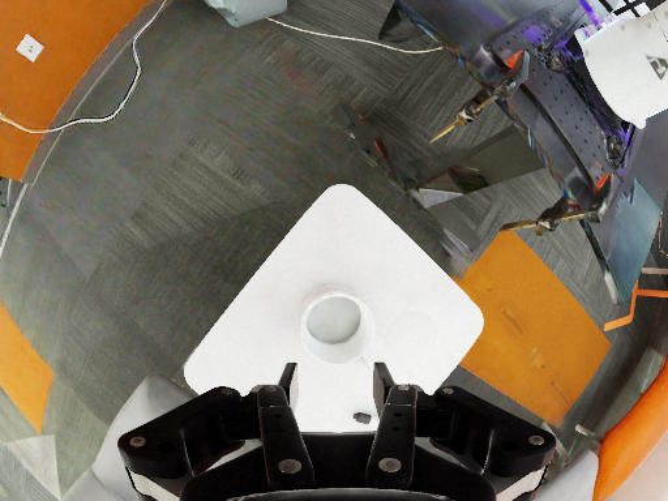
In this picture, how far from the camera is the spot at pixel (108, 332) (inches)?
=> 39.5 inches.
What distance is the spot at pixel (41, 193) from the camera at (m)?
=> 0.958 metres.
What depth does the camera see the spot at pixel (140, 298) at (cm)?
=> 101.9 centimetres.
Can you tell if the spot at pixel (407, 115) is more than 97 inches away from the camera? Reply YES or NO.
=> NO.
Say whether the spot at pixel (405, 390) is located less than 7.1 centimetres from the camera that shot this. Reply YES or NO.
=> NO.
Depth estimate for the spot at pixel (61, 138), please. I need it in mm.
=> 967 millimetres.
